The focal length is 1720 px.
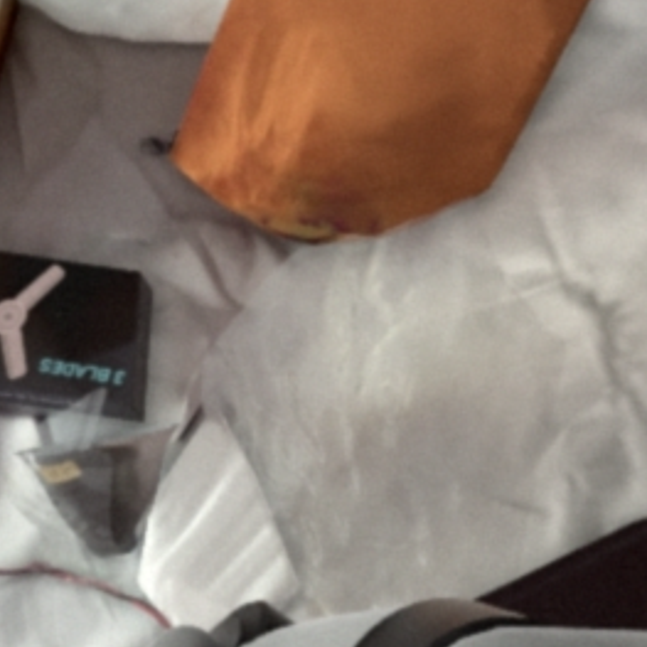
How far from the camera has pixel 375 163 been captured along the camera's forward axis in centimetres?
135.7

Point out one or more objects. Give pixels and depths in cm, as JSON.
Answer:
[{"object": "translucent grey cone", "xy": [79, 468], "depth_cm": 128.1}]

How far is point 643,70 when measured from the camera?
4.742 ft

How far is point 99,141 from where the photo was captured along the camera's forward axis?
60.31 inches

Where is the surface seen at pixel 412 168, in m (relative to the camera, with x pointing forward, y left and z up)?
(1.374, -0.071, 0.124)

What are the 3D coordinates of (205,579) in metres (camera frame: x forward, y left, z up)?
(1.300, 0.087, -0.190)

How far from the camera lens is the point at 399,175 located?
137.1 cm

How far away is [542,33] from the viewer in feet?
4.639

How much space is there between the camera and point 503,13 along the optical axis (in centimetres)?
141.1

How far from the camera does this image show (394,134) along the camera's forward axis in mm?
1358

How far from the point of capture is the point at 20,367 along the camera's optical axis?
1.405 m
